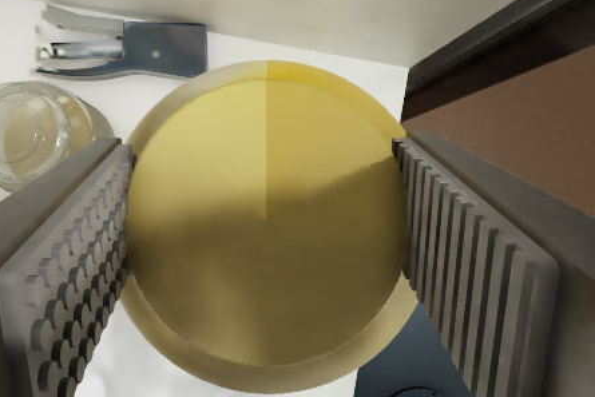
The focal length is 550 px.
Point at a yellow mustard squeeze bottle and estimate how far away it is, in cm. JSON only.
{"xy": [245, 226], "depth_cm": 9.4}
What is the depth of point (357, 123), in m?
0.10
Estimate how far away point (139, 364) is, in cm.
39.8
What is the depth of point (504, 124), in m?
1.40
